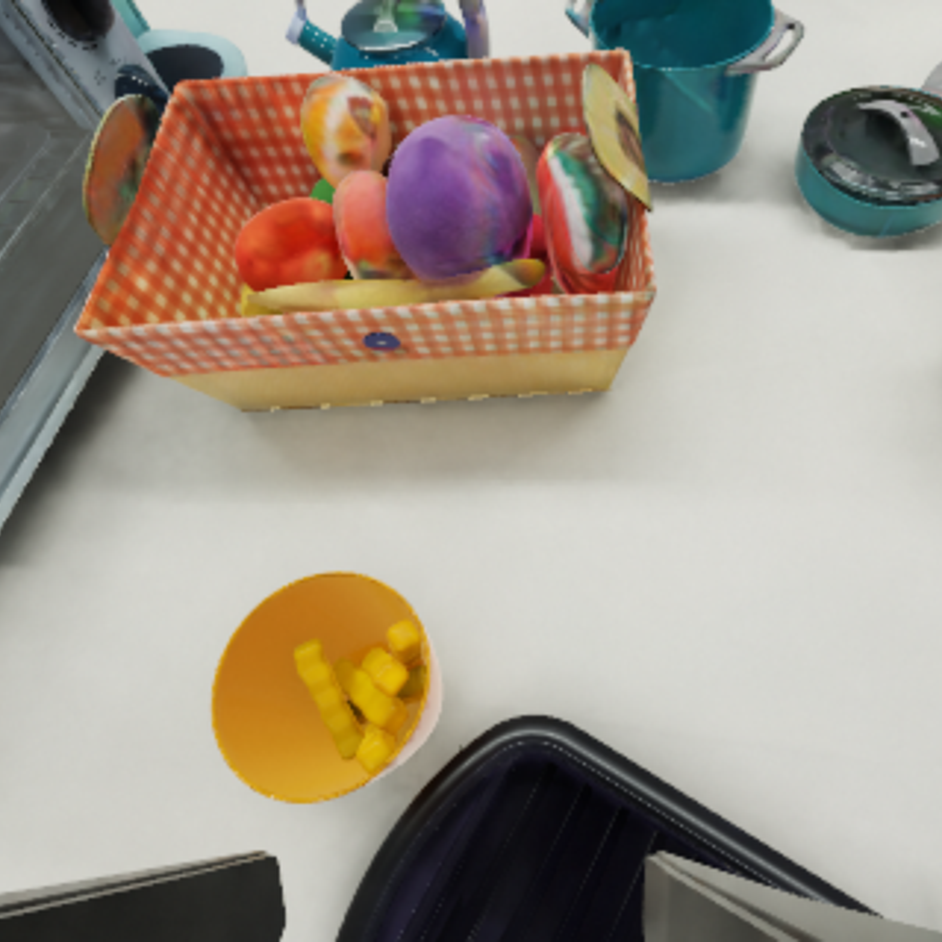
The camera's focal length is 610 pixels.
Could a parallel gripper set to 2.9 cm close around the purple toy vegetable near (475, 178)? Return a boolean. False
The orange patterned toy near (328, 116) and the purple toy vegetable near (475, 178): distance? Reply in plain English. Roughly 10.2 cm in a straight line.
Do you think the orange patterned toy near (328, 116) or the yellow fry near (375, 710) is closer to the camera? Reply in plain English. The yellow fry, it seems.
